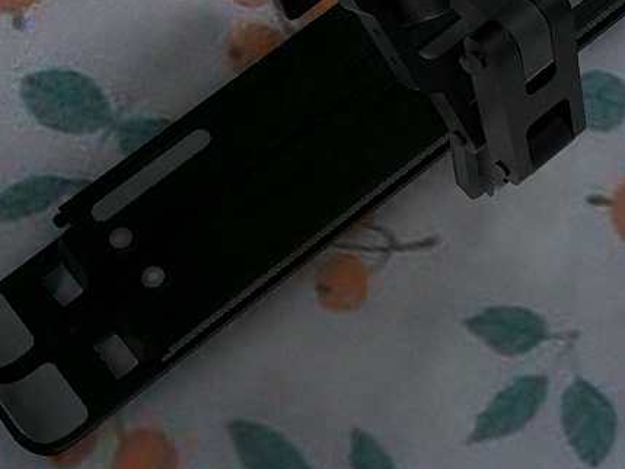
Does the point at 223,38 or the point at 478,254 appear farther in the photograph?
the point at 223,38

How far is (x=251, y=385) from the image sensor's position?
413 millimetres

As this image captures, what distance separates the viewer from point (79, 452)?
0.411 meters

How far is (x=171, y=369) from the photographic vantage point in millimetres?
416

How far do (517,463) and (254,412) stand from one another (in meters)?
0.082

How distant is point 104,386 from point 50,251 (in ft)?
0.169

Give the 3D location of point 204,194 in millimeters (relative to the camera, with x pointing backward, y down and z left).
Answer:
(-425, -13, 35)

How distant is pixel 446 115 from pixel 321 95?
0.269ft

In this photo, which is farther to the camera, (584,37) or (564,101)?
(584,37)

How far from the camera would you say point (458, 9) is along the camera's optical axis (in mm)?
322

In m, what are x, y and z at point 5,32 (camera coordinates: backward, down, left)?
(-0.479, -0.073, 0.111)

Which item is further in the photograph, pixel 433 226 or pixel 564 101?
pixel 433 226

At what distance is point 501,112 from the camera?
0.321 meters

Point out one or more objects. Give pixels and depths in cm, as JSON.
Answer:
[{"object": "black folding stand", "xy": [149, 255], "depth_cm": 41.8}]

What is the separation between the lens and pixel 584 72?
442mm

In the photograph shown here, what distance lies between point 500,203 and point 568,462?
0.288 feet

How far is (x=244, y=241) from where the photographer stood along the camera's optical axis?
415 mm

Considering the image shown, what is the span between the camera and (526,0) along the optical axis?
306 millimetres
